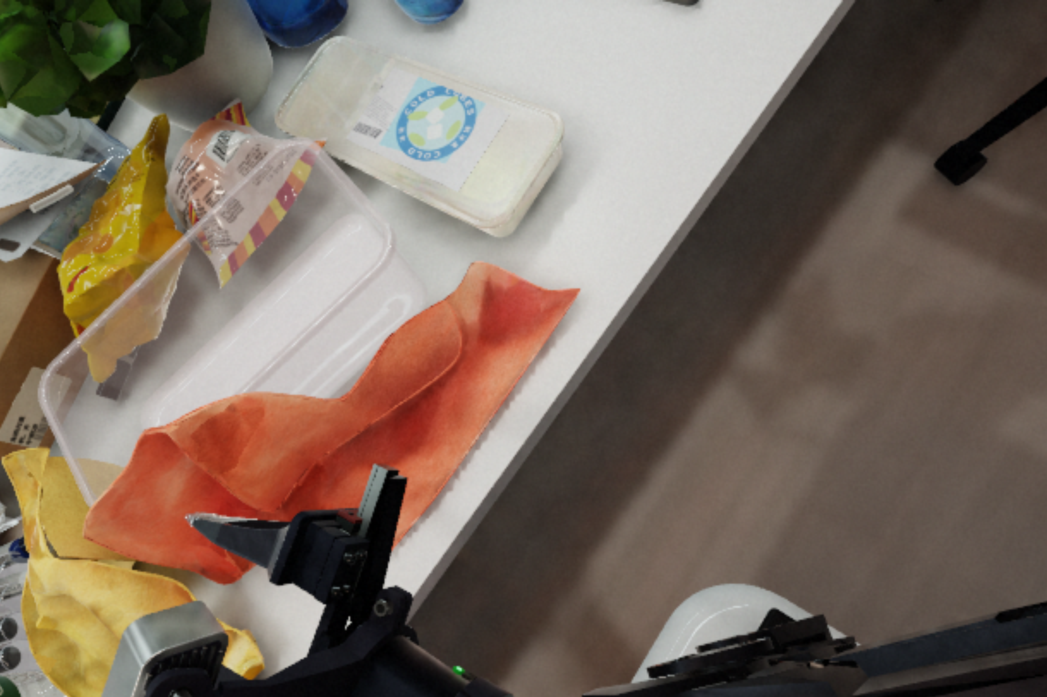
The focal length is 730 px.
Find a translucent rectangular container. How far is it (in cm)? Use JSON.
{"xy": [510, 148], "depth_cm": 53.0}
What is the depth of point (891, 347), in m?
1.115
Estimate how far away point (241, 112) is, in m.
0.631
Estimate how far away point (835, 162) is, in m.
1.227
